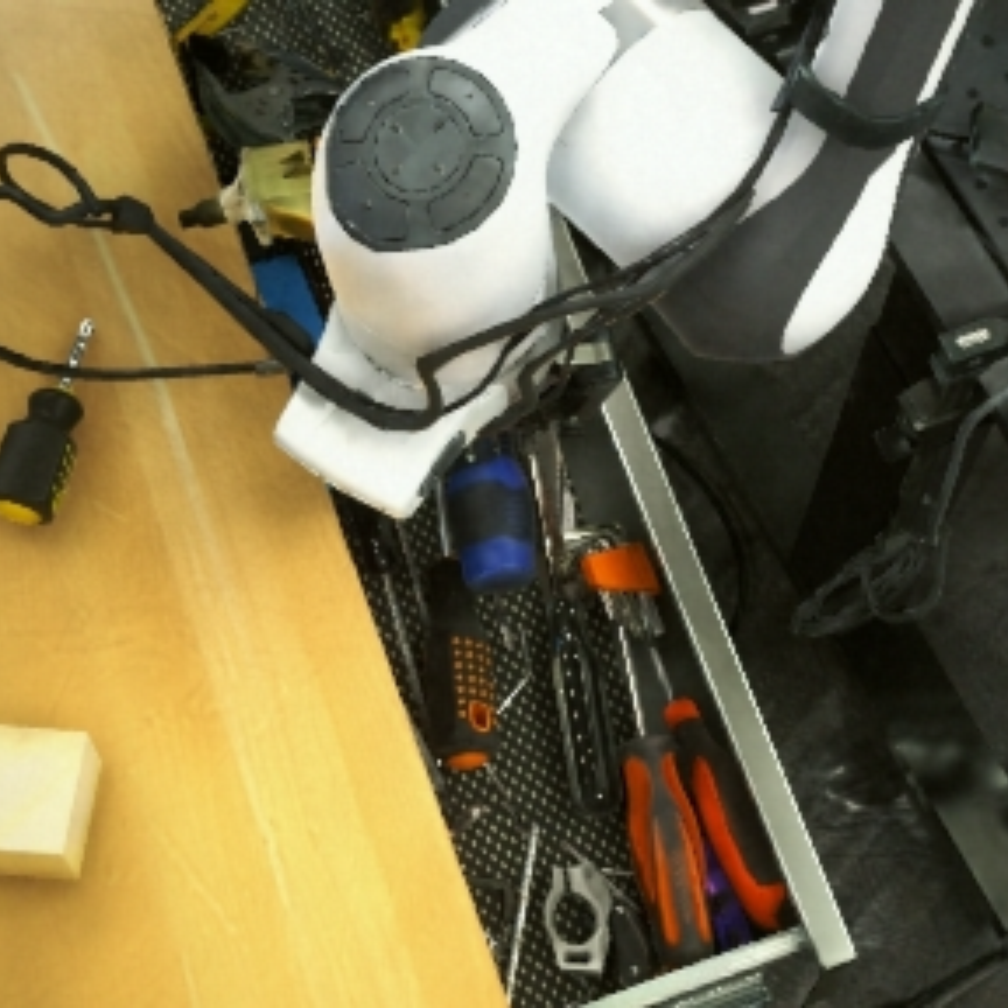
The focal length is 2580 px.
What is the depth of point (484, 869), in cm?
120.9
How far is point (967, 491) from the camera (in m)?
2.16
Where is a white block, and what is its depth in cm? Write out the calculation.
Position in the image: (8, 782)
Endpoints: (12, 874), (42, 728)
Size in pixels = sqrt((42 - 12)^2 + (874 - 728)^2) = 149 px
Physical size: about 6.4 cm
Depth = focal length * physical size / size in pixels = 2580 * 6.4 / 149 = 110.8 cm
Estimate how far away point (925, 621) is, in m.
2.11
